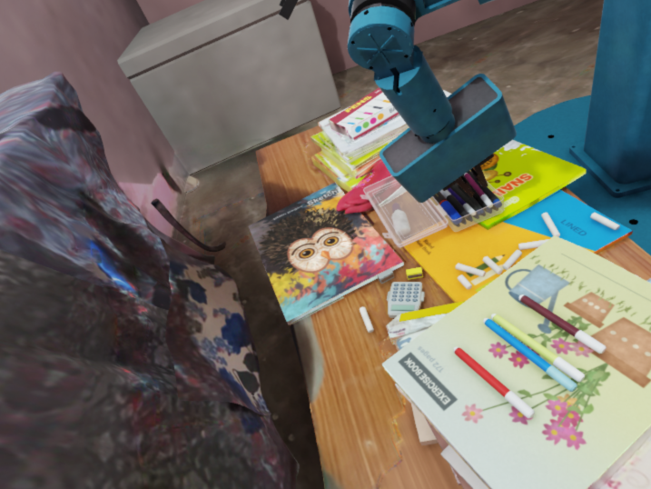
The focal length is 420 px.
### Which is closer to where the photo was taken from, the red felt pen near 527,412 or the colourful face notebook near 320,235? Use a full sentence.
In this photo, of the red felt pen near 527,412 and the colourful face notebook near 320,235, the one closer to the camera is the red felt pen.

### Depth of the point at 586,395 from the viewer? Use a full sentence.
The image puts the point at 586,395 at a depth of 13.6 inches.

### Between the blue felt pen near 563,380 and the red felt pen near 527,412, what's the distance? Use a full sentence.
Between the blue felt pen near 563,380 and the red felt pen near 527,412, the distance is 1.7 inches.

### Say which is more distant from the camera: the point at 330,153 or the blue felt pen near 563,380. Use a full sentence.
Between the point at 330,153 and the blue felt pen near 563,380, the object deeper in the scene is the point at 330,153.

